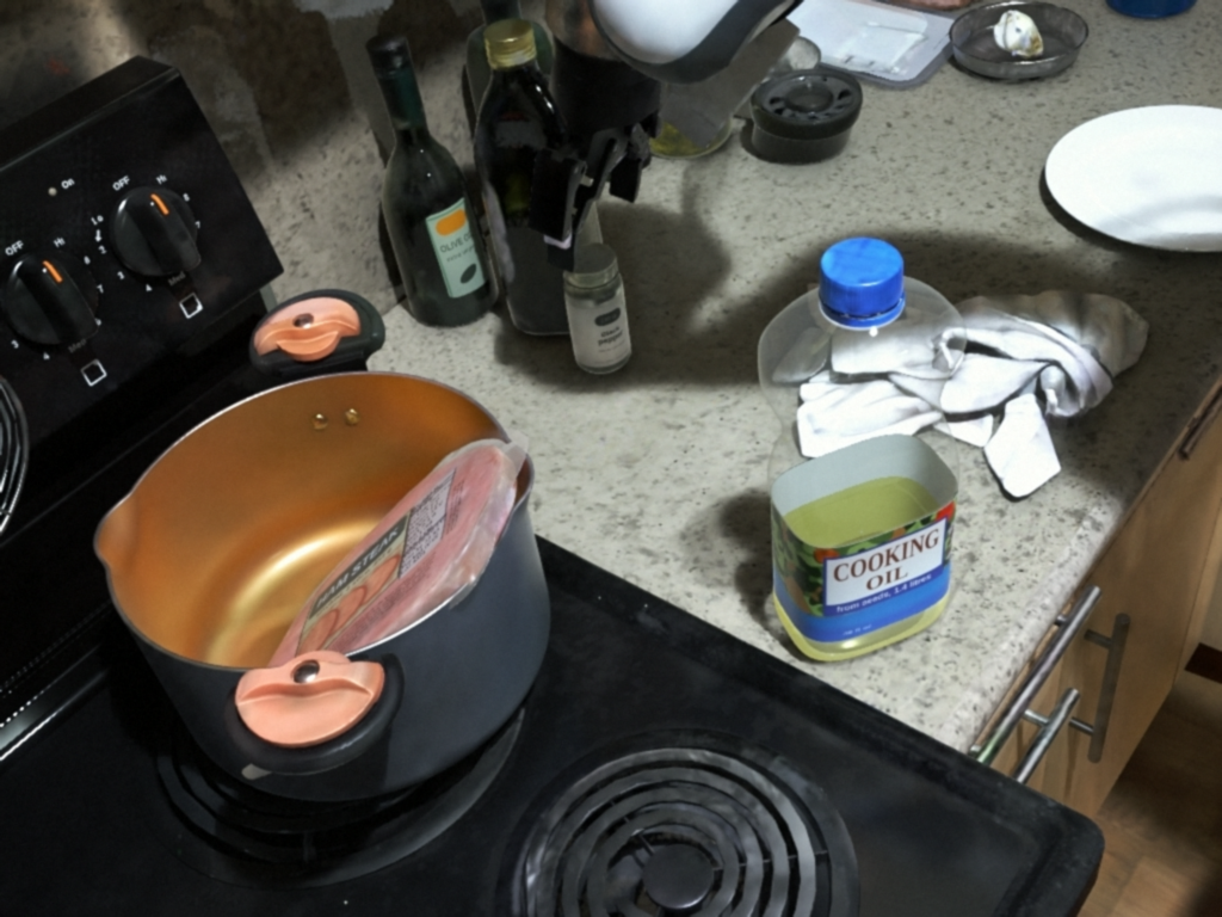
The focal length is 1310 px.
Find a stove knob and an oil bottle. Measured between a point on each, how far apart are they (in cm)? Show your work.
Stove knob: at (152, 217), depth ≈ 74.7 cm
Oil bottle: at (839, 377), depth ≈ 64.7 cm
Gap across the image ≈ 38.6 cm
Depth gap = 74.7 - 64.7 = 10.0 cm
Straight-line distance = √(gap across the image² + depth gap²) = √(38.6² + 10.0²) = 39.9 cm
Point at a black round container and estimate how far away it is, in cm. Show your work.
Location: (806, 130)
Opposite edges: (751, 115), (858, 115)
Size in the image = 858 - 751 = 107 px
True size ≈ 9.6 cm
Distance from the camera = focal length × true size / size in the image = 1310 × 9.6 / 107 = 117.5 cm
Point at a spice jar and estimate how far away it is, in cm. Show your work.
Location: (603, 339)
Opposite edges: (570, 330), (627, 321)
Size in the image = √((627 - 570)² + (330 - 321)²) = 58 px
True size ≈ 4.5 cm
Distance from the camera = focal length × true size / size in the image = 1310 × 4.5 / 58 = 101.6 cm
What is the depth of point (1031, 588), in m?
0.836
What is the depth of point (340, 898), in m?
0.693
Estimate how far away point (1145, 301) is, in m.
1.025
